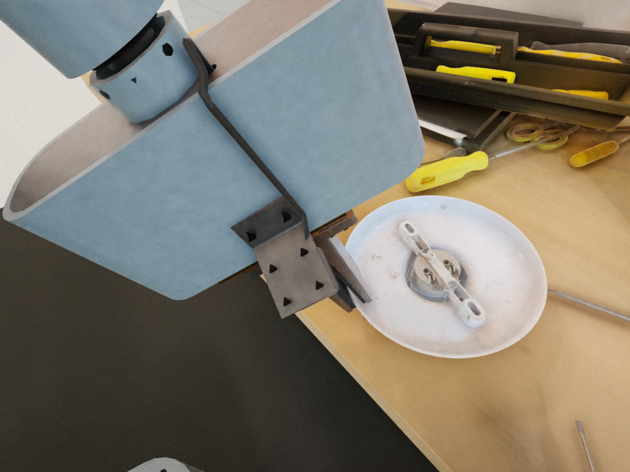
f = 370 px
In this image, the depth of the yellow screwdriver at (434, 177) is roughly 37.9 cm.
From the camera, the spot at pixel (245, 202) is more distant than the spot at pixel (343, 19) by 4.3 cm.
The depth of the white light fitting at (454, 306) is 26.1 cm.
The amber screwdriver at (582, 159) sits 38.0 cm from the camera.
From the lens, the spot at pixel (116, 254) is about 15.3 cm away.
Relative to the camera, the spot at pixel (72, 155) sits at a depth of 13.7 cm.
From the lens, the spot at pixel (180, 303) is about 121.6 cm away.
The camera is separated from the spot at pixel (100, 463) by 93.3 cm.
